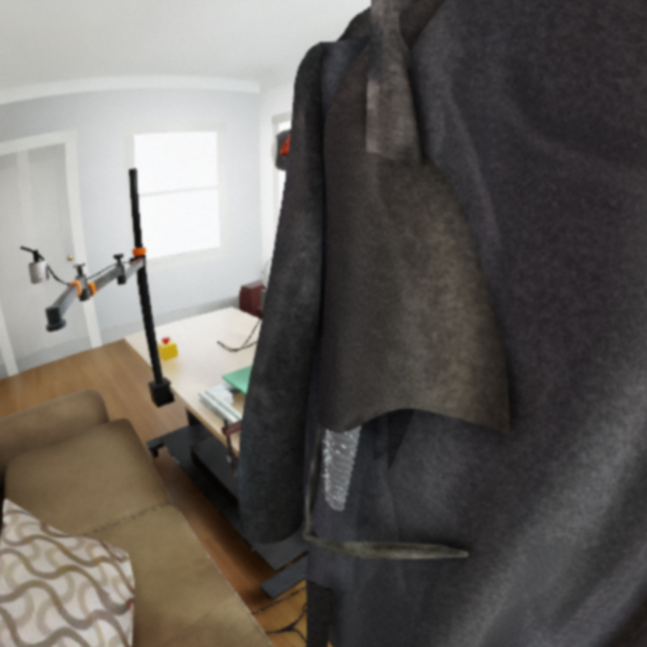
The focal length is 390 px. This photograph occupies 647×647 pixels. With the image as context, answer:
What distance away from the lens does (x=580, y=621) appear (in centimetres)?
23.1

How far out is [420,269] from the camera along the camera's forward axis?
26.3cm

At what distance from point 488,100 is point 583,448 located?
24.8cm

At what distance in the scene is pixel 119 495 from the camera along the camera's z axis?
1.092 m

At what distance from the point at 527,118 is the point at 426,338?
0.525 ft

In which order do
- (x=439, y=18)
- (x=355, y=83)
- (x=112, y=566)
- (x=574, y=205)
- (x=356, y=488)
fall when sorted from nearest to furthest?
1. (x=574, y=205)
2. (x=439, y=18)
3. (x=355, y=83)
4. (x=356, y=488)
5. (x=112, y=566)

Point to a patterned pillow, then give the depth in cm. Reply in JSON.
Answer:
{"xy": [66, 595], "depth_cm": 53.3}

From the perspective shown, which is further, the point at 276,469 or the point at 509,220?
the point at 276,469

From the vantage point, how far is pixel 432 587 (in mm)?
325

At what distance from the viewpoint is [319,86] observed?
31.9cm

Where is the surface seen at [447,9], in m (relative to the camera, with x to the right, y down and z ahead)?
(0.086, -0.233, 0.216)

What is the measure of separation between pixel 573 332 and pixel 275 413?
0.302 meters

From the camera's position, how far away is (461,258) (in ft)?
0.843

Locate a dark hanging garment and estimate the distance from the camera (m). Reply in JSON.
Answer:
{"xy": [518, 126], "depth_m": 0.205}

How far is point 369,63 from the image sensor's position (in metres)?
0.266

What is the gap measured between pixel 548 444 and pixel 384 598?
0.281 m

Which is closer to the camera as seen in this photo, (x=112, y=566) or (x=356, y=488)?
(x=356, y=488)

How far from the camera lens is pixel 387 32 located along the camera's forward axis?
0.247m

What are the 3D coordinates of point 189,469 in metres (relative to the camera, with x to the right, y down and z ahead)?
(-0.638, 0.674, 1.695)
